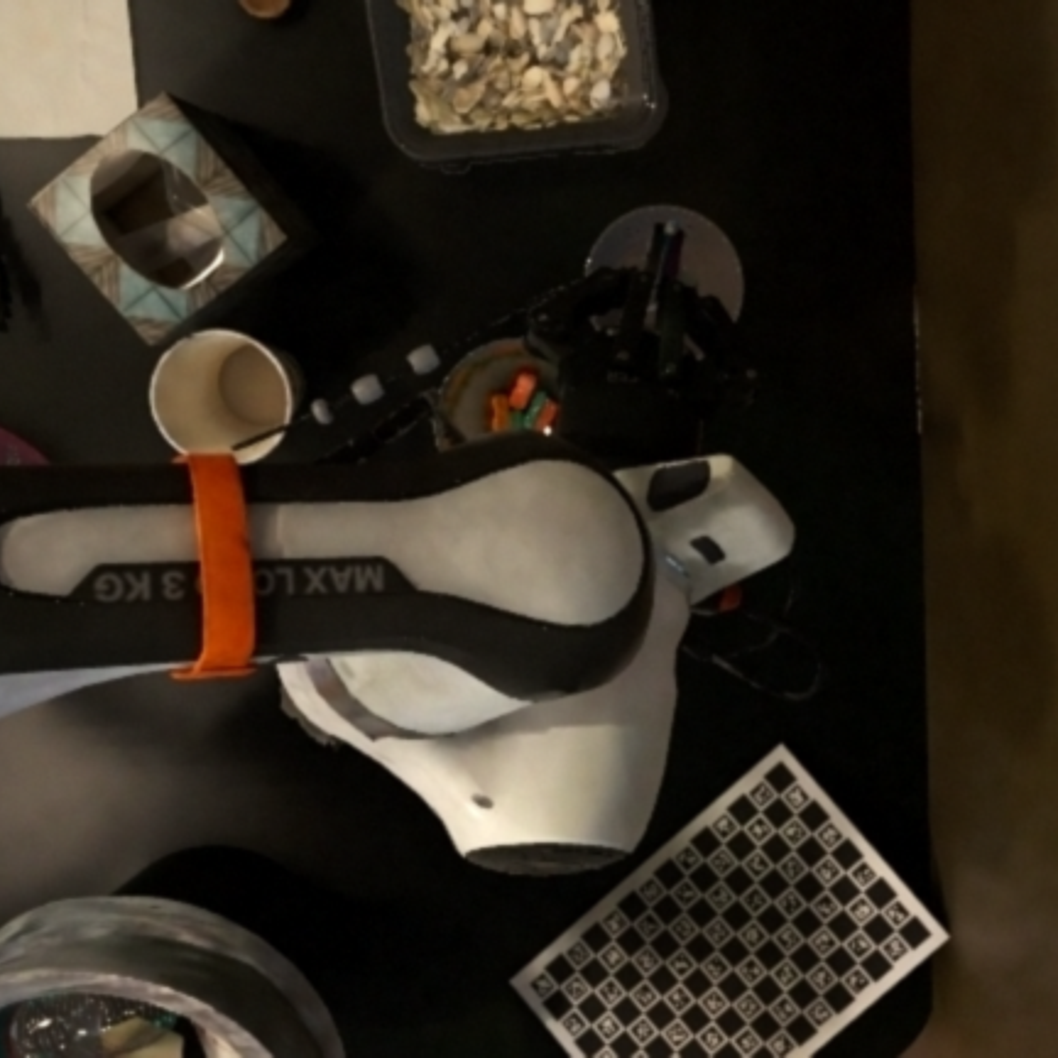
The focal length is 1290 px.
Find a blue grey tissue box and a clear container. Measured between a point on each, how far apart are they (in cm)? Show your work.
Blue grey tissue box: at (187, 177), depth ≈ 79.0 cm
Clear container: at (601, 138), depth ≈ 87.4 cm
Difference across the image ≈ 25.1 cm
Depth difference = 87.4 - 79.0 = 8.4 cm
Distance = √(difference across the image² + depth difference²) = √(25.1² + 8.4²) = 26.5 cm
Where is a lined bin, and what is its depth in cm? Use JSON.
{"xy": [199, 978], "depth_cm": 75.9}
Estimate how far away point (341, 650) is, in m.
0.412
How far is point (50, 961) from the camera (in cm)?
74.4
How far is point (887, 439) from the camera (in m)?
1.003
